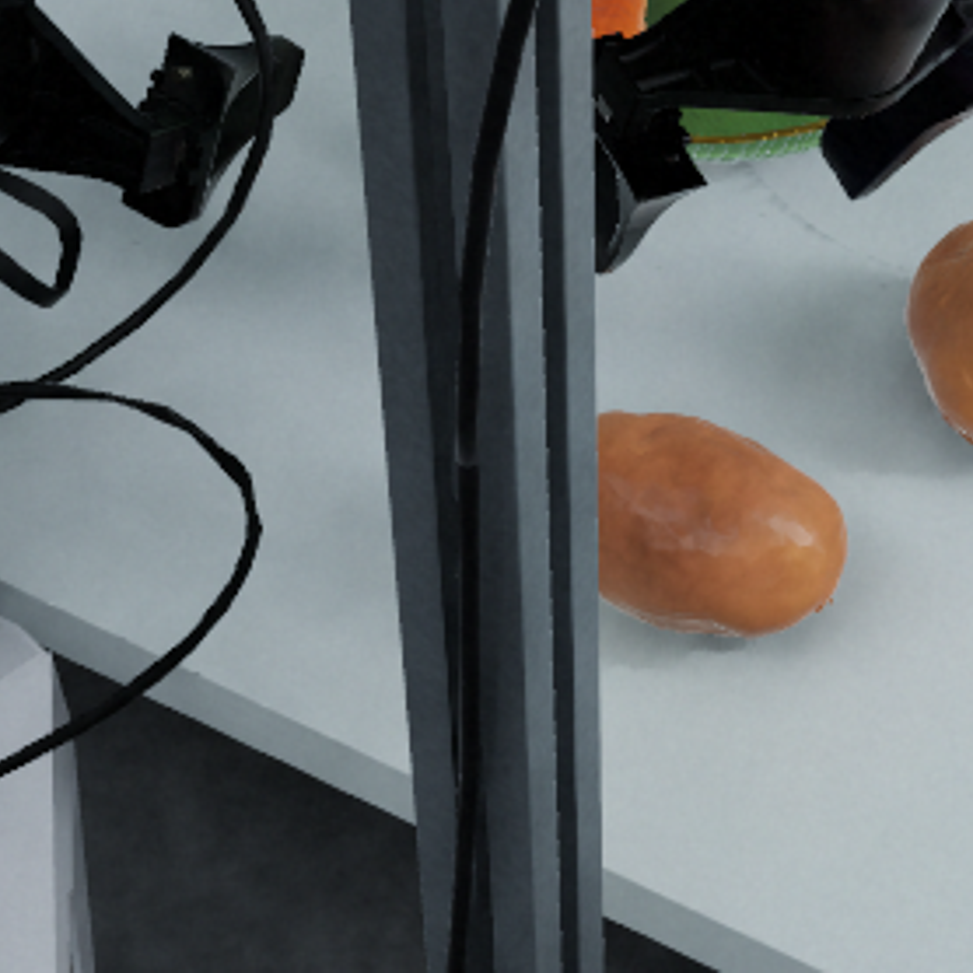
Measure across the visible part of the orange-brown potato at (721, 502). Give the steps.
True size ≈ 6.2 cm
Endpoints: (714, 633), (726, 427)
Size in the image = sqrt((726 - 714)^2 + (633 - 427)^2) = 206 px
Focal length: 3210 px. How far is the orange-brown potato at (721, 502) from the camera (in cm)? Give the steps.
Depth = focal length * true size / size in the image = 3210 * 6.2 / 206 = 96.6 cm
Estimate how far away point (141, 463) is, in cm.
102.8
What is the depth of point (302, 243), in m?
1.103
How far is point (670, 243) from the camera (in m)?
1.111
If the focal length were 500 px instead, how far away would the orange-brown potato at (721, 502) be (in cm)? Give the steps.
Depth = focal length * true size / size in the image = 500 * 6.2 / 206 = 15.0 cm
